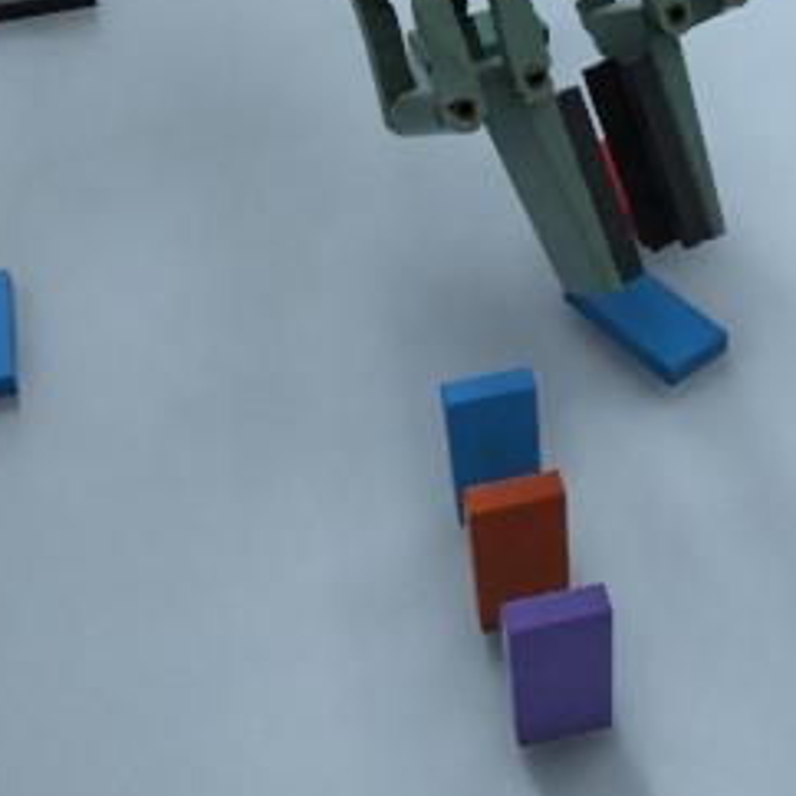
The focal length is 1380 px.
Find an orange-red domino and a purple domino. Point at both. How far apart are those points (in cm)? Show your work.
Orange-red domino: at (504, 534), depth ~ 28.4 cm
Purple domino: at (541, 649), depth ~ 26.4 cm
Difference in the image plane ~ 2.0 cm
Depth difference = 28.4 - 26.4 = 2.0 cm
Total distance = sqrt(difference in the image plane**2 + depth difference**2) = sqrt(2.0**2 + 2.0**2) = 2.8 cm
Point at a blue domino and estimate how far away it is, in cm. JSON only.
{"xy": [643, 307], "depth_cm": 37.0}
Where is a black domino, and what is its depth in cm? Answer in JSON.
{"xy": [14, 4], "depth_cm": 49.2}
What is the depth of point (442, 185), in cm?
42.1
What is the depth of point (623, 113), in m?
0.35
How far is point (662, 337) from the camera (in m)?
0.36
